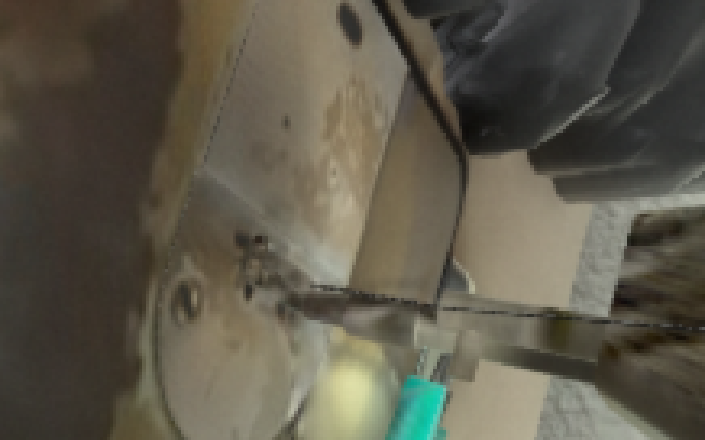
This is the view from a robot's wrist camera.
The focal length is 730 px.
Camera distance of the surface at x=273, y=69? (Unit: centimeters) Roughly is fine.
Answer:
14
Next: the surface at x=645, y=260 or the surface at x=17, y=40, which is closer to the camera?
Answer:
surface at x=17, y=40
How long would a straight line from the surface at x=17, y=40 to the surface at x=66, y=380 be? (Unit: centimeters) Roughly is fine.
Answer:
5
